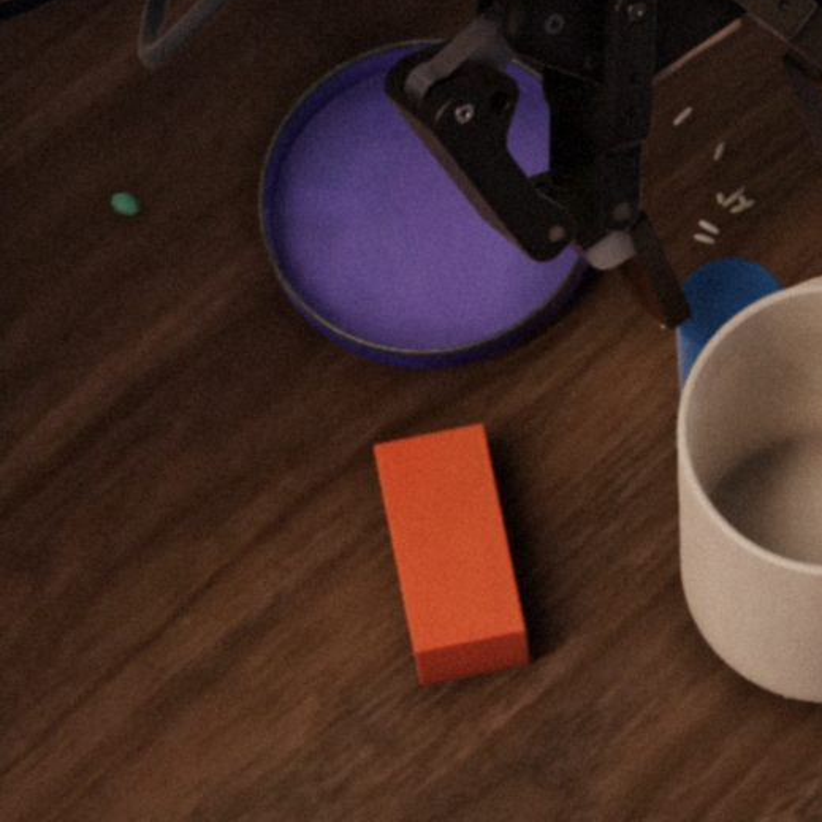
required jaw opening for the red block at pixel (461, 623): 3 cm
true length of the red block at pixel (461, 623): 7 cm
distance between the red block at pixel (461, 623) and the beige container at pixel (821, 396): 11 cm
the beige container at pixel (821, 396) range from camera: 130 cm
